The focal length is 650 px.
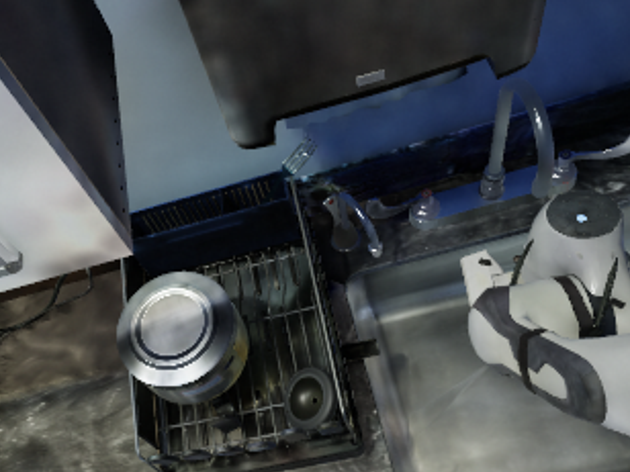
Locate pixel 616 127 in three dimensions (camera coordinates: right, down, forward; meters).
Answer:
(0.457, -0.160, 1.154)

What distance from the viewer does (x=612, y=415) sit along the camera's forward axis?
1.886 feet

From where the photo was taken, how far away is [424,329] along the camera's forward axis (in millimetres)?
1181

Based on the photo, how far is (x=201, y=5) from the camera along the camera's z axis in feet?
1.800

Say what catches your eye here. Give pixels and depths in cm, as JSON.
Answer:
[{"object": "metal container", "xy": [197, 362], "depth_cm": 79.6}, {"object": "gooseneck faucet spout", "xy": [493, 170], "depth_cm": 105.4}, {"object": "cabinet", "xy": [25, 21], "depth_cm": 49.5}, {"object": "black container", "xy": [215, 231], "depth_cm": 99.5}]

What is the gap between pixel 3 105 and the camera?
43.2 centimetres

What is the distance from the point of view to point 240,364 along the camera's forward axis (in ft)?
2.831

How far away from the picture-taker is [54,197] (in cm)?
51.8

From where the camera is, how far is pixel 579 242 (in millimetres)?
746

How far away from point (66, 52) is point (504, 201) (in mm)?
738

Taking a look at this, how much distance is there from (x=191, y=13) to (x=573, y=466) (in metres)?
0.866

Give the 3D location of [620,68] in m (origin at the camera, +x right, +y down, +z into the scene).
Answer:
(0.420, -0.229, 1.059)

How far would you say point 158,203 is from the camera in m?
1.051
